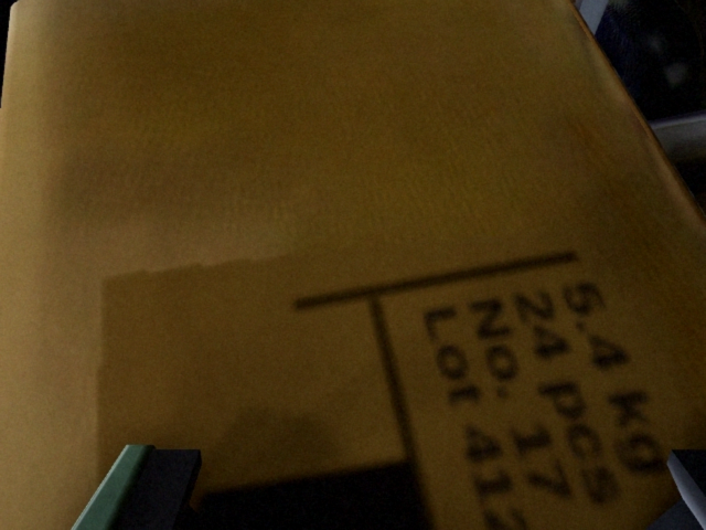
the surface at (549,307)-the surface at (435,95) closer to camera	the surface at (549,307)
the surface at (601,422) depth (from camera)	106 millimeters
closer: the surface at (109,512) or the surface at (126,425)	the surface at (109,512)
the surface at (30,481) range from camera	101 millimeters
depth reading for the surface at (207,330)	115 millimeters
